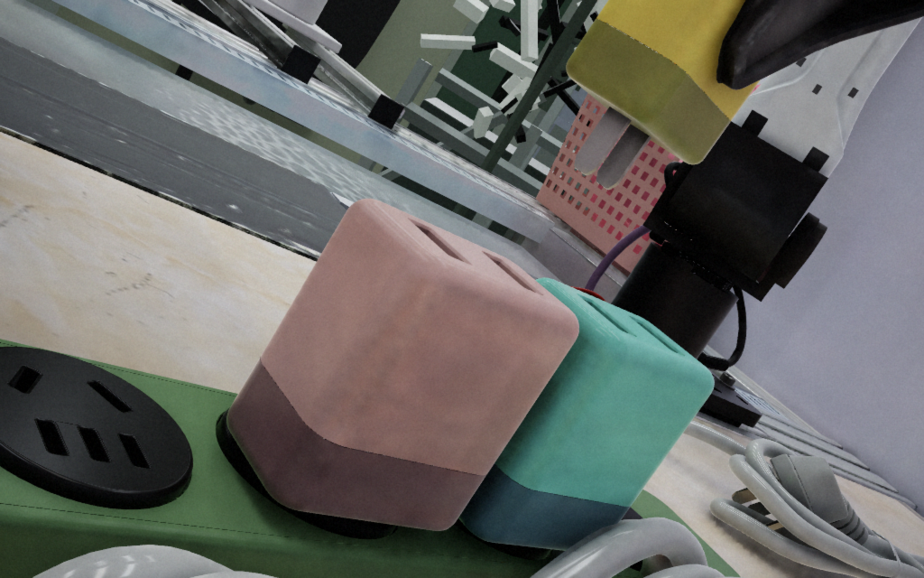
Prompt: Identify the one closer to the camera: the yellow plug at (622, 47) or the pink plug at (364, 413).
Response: the pink plug

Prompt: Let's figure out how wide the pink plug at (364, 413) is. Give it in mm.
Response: 44 mm

